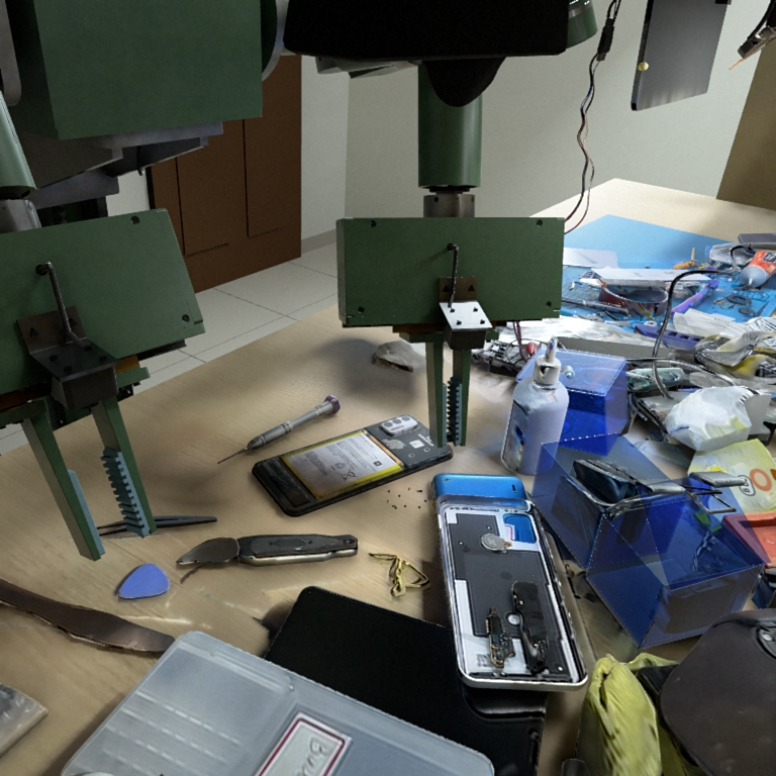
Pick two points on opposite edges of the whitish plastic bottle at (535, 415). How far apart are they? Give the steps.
True size ≈ 12.4 cm
Opposite edges: (521, 474), (556, 335)
Size in the image = √((556 - 521)² + (474 - 335)²) = 143 px
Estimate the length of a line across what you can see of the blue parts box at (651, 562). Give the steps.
True size ≈ 11.0 cm
Opposite edges: (590, 582), (753, 529)
Size in the image = √((753 - 590)² + (582 - 529)²) = 171 px
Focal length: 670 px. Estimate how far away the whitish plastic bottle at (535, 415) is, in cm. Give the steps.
Distance = focal length × true size / size in the image = 670 × 12.4 / 143 = 58.1 cm
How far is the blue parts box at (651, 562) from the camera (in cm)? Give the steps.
Distance = focal length × true size / size in the image = 670 × 11.0 / 171 = 43.1 cm
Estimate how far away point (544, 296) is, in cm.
47.3
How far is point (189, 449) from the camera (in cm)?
58.4
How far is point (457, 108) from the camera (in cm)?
43.4
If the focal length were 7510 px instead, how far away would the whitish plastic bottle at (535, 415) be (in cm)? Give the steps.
Distance = focal length × true size / size in the image = 7510 × 12.4 / 143 = 651.2 cm
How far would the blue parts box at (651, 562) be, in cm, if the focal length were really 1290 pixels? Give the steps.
Distance = focal length × true size / size in the image = 1290 × 11.0 / 171 = 83.0 cm
